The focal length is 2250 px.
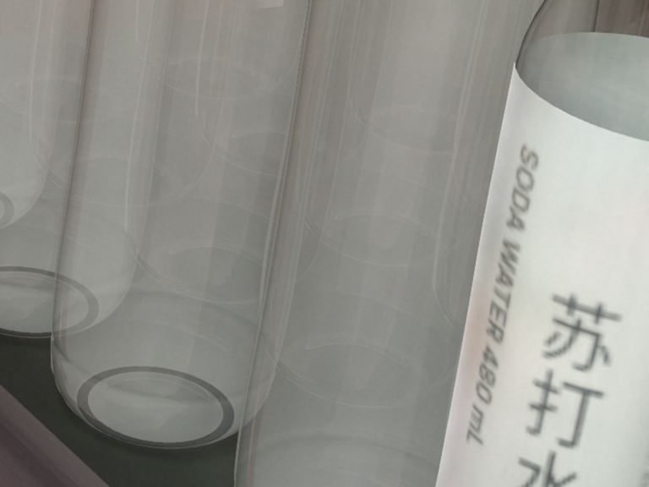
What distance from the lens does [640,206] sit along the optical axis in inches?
17.15

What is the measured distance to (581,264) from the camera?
0.444 meters

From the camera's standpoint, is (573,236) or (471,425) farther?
(471,425)

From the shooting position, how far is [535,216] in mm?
448

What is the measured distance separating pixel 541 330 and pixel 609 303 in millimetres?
16

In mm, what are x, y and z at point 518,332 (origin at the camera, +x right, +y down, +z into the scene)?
(39, 18, 458)

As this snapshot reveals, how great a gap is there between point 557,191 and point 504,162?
0.059 ft

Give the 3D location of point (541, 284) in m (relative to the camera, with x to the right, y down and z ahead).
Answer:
(0.043, 0.008, 0.451)

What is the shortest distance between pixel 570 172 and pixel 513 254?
25 mm

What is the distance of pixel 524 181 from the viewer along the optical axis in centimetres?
44.9

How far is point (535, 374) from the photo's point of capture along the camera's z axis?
0.458 metres

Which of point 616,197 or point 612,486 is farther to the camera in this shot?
point 612,486

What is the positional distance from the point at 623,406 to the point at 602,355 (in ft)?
0.041

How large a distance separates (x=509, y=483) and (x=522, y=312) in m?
0.039

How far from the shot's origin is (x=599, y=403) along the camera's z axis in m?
0.455

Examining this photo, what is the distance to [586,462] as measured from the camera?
1.513 feet

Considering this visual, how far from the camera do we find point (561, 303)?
44.9 centimetres

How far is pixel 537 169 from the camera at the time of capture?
1.461ft

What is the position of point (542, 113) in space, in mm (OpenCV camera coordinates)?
(43, -25, 442)

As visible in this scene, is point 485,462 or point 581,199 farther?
point 485,462
